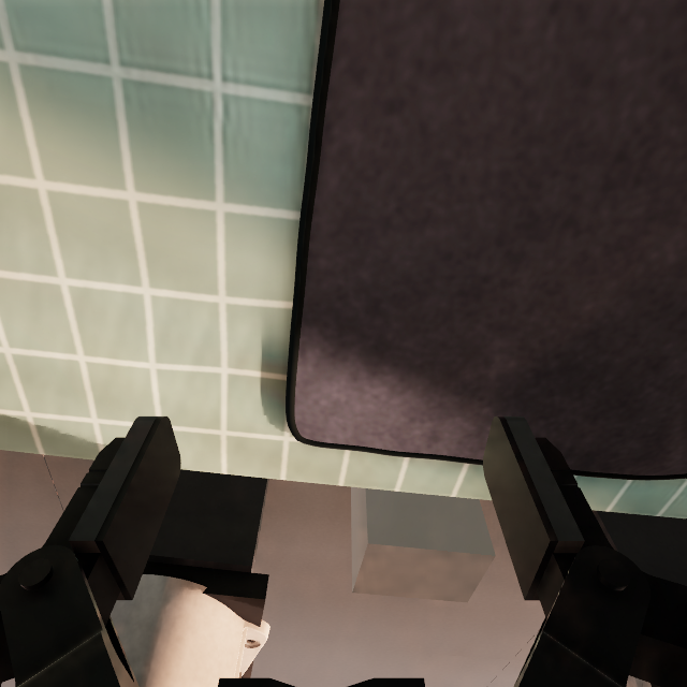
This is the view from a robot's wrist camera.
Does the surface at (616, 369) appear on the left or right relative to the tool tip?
Easy: right.
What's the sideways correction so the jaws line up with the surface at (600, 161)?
Roughly 111 mm to the right for the surface at (600, 161).
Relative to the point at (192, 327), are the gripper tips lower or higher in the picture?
In the picture, the gripper tips appear lower than the point at (192, 327).
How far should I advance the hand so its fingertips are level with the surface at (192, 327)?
112 mm in the pointing direction.
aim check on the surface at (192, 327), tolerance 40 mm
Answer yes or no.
no
